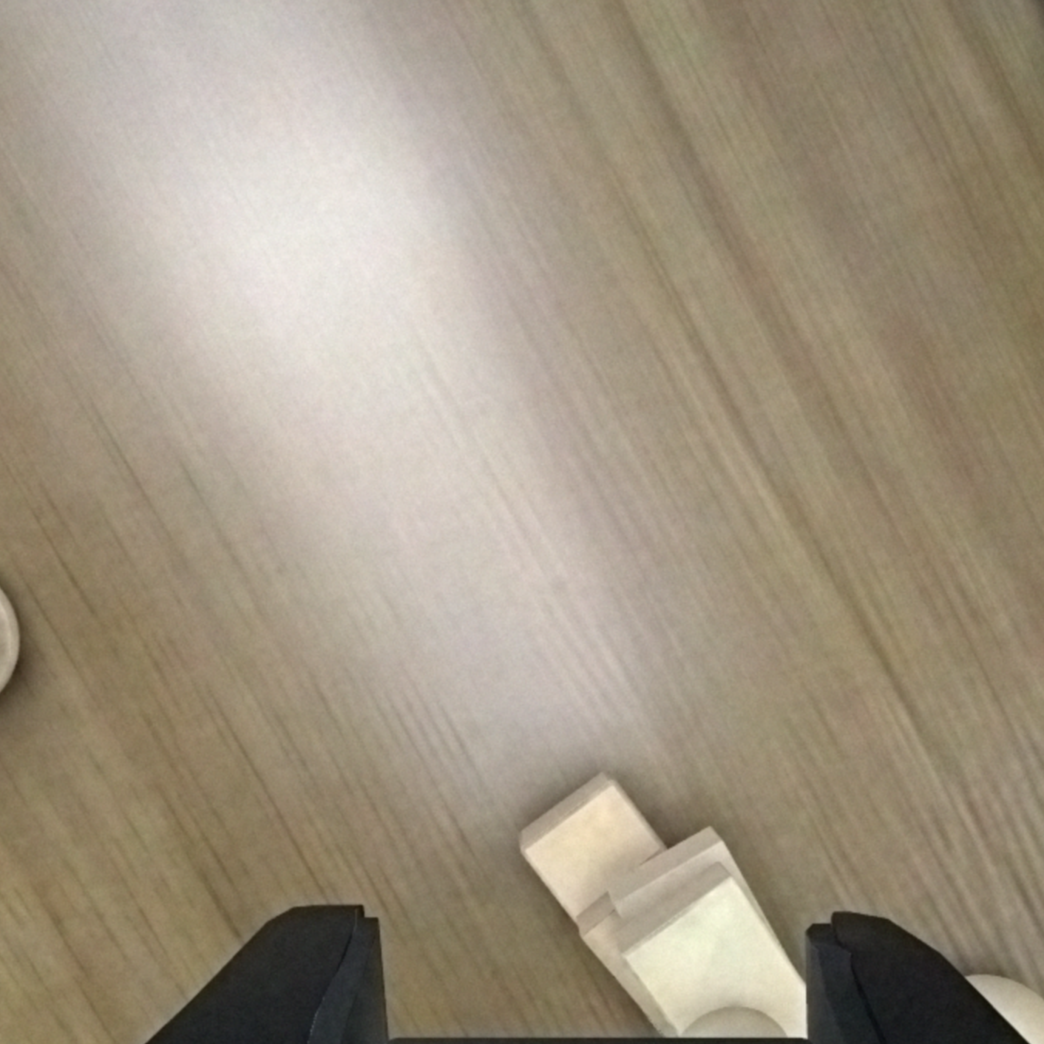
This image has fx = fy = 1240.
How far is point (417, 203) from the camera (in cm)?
31.5
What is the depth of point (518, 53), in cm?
31.6
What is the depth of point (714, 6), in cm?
32.0
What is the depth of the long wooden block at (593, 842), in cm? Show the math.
Physical size ≈ 3.0 cm
Edge pixels: (543, 881), (637, 810)
Size in pixels = √((637 - 543)² + (881 - 810)²) = 118 px
Depth = focal length × physical size / size in pixels = 1240 × 3.0 / 118 = 31.5 cm
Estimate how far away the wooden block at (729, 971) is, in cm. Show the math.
Physical size ≈ 3.0 cm
Edge pixels: (664, 1017), (774, 940)
Size in pixels = √((774 - 664)² + (1017 - 940)²) = 134 px
Depth = focal length × physical size / size in pixels = 1240 × 3.0 / 134 = 27.8 cm
